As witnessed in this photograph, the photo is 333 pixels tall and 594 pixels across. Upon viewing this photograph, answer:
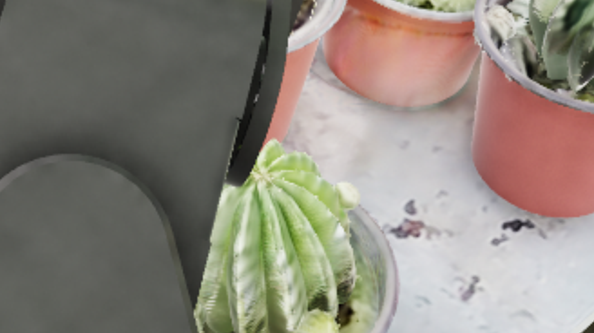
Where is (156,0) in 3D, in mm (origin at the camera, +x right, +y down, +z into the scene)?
(-32, -37, 348)

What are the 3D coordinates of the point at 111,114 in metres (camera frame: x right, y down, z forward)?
(-0.041, -0.011, 0.337)

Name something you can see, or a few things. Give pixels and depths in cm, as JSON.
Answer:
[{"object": "reddish pot", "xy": [549, 134], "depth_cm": 73.7}]

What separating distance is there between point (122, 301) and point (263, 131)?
63 mm

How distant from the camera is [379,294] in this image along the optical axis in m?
0.639

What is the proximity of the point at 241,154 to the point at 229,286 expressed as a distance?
0.773 ft

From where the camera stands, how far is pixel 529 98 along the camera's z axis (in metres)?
0.727

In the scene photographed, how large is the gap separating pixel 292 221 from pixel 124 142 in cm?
25.3

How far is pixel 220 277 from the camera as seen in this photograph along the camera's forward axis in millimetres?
594

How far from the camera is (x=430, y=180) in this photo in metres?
0.797

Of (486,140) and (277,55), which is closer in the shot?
(277,55)

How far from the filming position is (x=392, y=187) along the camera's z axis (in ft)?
2.593

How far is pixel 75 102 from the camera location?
335 mm

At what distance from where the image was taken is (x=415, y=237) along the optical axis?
0.769 meters

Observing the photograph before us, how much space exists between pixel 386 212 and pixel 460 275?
5.2 centimetres

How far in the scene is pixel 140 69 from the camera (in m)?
0.341

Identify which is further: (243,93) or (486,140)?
(486,140)
